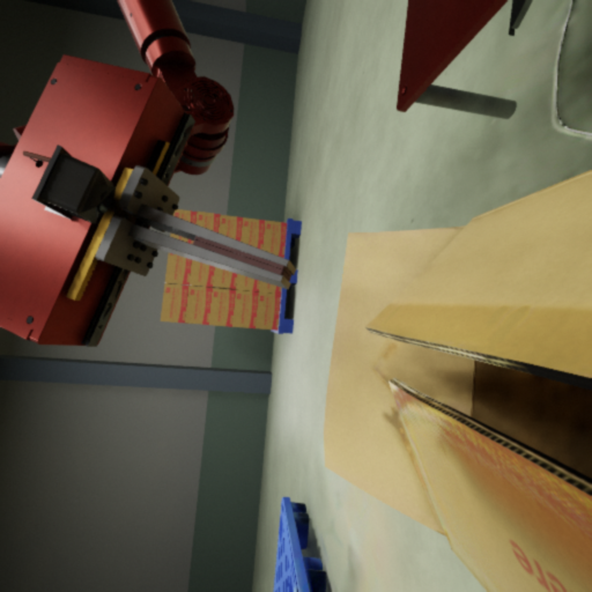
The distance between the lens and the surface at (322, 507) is 4.9 feet.
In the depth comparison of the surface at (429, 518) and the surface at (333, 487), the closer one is the surface at (429, 518).
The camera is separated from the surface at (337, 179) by 5.9 feet.
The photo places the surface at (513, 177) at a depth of 1.8 feet.
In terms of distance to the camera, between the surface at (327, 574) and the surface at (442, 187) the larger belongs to the surface at (327, 574).
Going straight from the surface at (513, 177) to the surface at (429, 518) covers 1.7 feet.
